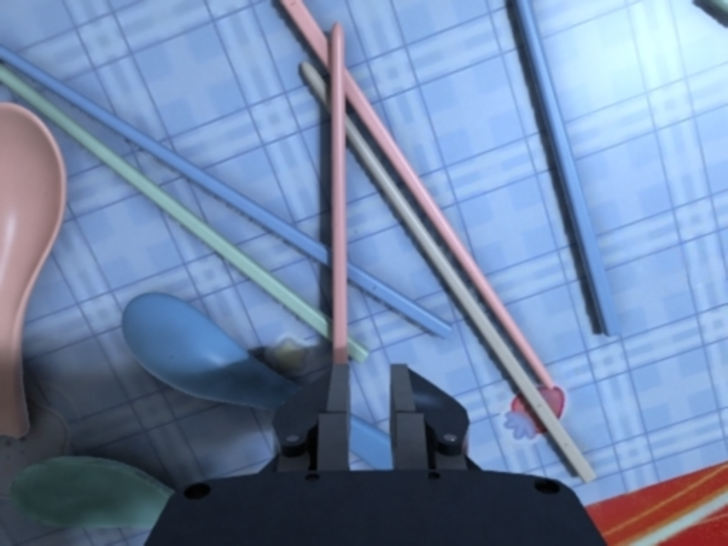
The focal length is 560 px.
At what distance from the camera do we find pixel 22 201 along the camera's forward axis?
23.5cm

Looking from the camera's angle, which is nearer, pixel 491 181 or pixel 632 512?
pixel 491 181

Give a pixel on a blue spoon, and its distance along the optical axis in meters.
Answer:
(212,373), 0.236 meters

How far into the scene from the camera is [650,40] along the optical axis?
0.225 m

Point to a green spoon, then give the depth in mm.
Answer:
[60, 491], 261 mm

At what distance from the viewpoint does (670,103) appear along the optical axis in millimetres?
231

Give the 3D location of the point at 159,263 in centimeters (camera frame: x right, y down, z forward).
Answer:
(-9.0, -0.4, 24.6)

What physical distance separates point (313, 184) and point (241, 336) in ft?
0.252

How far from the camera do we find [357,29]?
0.731ft

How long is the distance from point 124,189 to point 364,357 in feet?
0.415

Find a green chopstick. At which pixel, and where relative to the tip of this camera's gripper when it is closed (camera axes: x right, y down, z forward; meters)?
[231, 253], offset (-0.059, -0.054, 0.033)

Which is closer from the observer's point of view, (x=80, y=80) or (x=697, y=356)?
(x=80, y=80)

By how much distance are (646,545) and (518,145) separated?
0.706 ft

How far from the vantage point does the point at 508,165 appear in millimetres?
237

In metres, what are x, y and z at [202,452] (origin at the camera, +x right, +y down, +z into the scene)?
(-0.078, 0.087, 0.269)

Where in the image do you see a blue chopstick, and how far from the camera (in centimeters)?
(191, 168), 23.0 centimeters

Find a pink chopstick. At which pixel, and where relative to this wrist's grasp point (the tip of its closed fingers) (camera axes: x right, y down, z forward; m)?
(341, 290), offset (-0.011, -0.039, 0.031)

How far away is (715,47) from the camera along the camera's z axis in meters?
0.226

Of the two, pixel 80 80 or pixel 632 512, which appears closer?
pixel 80 80

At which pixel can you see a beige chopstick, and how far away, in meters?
[560,438], 0.261 meters

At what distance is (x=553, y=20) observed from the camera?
0.223 m

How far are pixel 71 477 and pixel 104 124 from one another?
163 millimetres

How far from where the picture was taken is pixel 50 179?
0.229 meters
